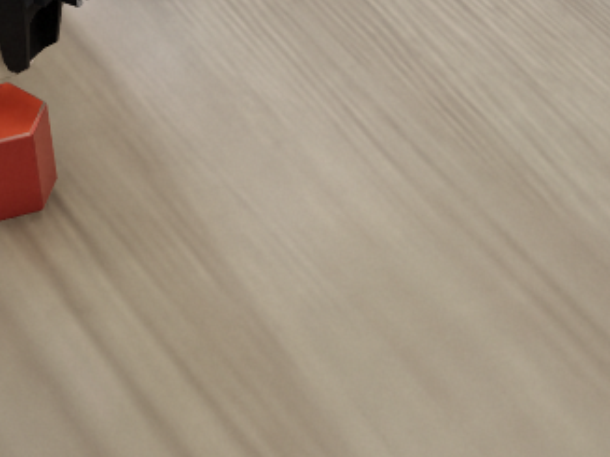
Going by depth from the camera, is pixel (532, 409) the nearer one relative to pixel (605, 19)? Yes.
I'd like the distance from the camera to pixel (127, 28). 1013 mm.
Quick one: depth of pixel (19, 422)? 825 mm.
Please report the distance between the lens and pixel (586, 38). 1000 mm.
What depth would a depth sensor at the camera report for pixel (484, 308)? 867 mm.
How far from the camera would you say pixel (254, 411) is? 827 mm.
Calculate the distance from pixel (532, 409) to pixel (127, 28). 291 mm.
